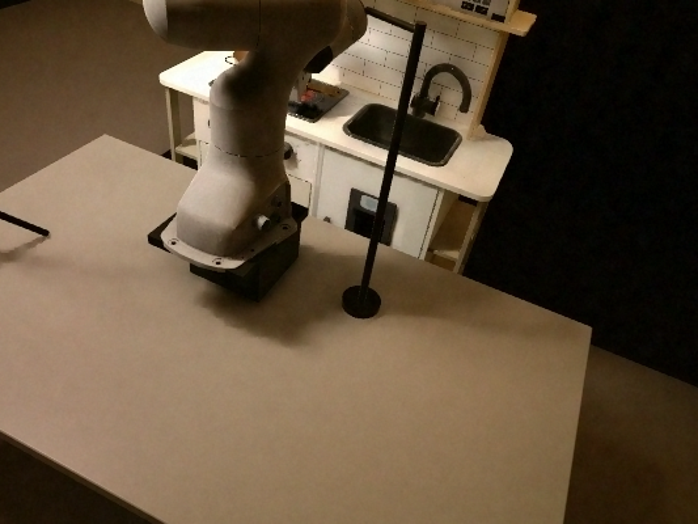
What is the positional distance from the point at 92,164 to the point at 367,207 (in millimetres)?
590

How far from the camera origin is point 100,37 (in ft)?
8.710

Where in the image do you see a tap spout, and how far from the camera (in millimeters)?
(465,93), 1191 millimeters

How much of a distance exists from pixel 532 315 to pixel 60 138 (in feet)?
5.783

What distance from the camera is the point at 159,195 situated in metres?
1.140

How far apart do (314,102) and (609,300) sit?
44.46 inches

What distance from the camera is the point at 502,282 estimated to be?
5.713ft

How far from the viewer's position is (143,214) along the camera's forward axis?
3.581 feet

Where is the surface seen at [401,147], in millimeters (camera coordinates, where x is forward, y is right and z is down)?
(1307, 124, -270)

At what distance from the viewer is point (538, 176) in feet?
6.972

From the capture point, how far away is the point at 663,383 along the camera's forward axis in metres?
1.529

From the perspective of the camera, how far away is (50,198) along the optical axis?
1089mm

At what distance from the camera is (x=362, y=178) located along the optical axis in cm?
119.7

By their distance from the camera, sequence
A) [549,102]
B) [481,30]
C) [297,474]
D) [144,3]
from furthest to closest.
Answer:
[549,102] > [481,30] > [297,474] > [144,3]

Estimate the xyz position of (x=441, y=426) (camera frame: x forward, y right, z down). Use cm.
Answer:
(82.7, 13.9, 24.5)

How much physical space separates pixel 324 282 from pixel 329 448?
1.081ft

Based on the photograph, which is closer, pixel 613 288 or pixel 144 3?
pixel 144 3

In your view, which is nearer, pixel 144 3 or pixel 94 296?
pixel 144 3
